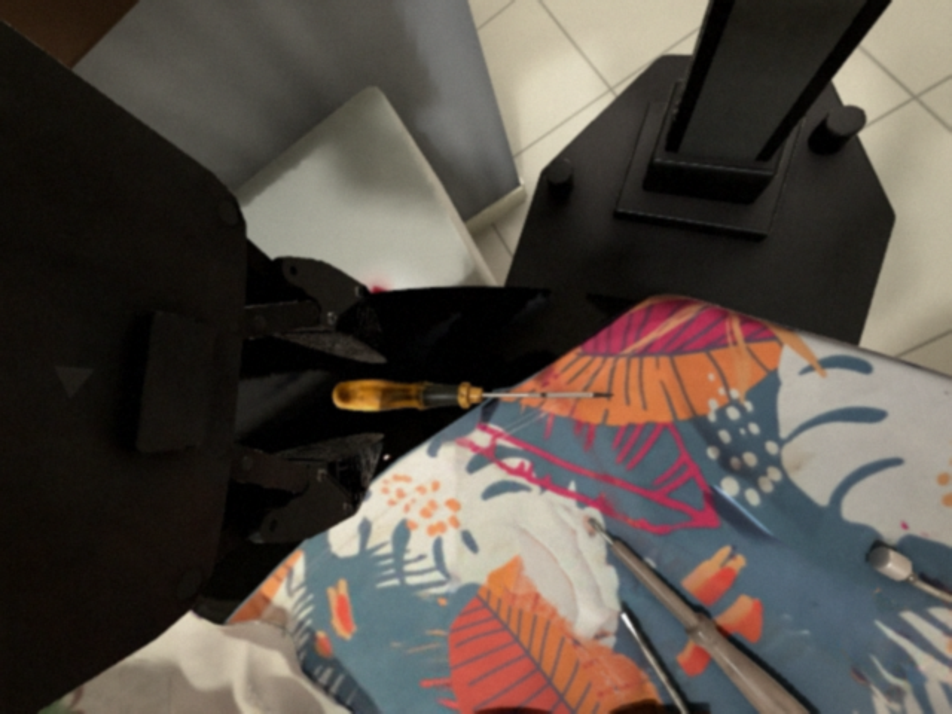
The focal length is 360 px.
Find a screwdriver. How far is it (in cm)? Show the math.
Location: (359, 390)
Edge pixels: (333, 394), (614, 394)
Apparent span = 614 - 333 = 281 px
Actual span ≈ 16.5 cm
Depth = focal length × actual span / apparent span = 360 × 16.5 / 281 = 21.1 cm
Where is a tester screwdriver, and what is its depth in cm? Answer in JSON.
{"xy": [762, 684], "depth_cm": 15.0}
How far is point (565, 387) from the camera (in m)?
0.200
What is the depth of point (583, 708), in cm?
17.9
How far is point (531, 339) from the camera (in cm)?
21.2
